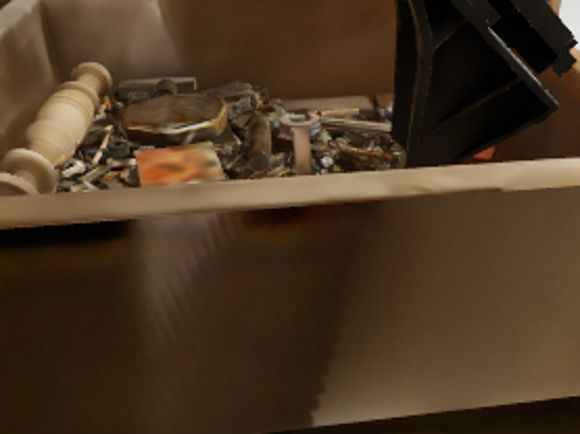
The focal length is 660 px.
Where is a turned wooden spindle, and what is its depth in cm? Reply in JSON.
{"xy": [69, 103], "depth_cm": 37.7}
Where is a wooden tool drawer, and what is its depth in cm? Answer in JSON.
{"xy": [213, 311], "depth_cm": 23.3}
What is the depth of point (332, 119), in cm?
44.6
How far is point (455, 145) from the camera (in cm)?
31.5
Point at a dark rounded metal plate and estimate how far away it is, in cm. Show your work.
Location: (211, 111)
Edges: (119, 121), (227, 121)
Span in the image = 227 - 119 = 108 px
Real span ≈ 6.4 cm
Distance = focal length * real span / span in the image = 660 * 6.4 / 108 = 39.1 cm
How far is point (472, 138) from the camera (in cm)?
31.4
